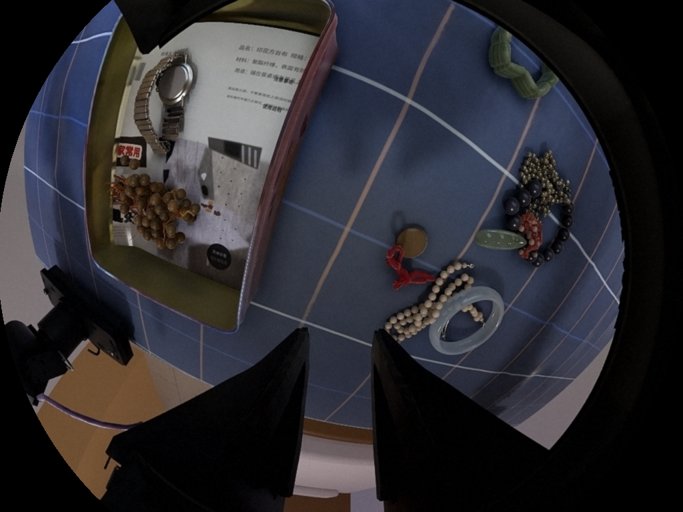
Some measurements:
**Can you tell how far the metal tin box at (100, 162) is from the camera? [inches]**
4.0 inches.

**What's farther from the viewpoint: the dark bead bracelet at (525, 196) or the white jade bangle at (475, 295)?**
The white jade bangle.

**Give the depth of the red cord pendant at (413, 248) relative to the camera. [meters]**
0.164 meters.

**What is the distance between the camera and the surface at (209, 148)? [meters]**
0.134 meters.

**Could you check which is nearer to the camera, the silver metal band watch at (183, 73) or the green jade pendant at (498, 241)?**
The silver metal band watch.

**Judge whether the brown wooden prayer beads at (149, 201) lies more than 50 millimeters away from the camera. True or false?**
True.

